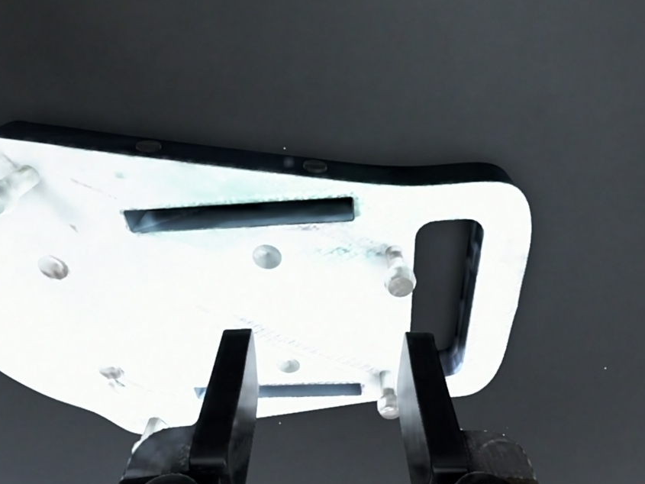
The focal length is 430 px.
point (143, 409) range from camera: 24.9 cm
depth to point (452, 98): 17.2 cm
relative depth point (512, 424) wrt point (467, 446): 19.9 cm
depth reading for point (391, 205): 17.4 cm
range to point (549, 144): 18.0 cm
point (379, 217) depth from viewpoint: 17.6 cm
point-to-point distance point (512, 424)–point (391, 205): 19.7 cm
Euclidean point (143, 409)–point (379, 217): 18.5 cm
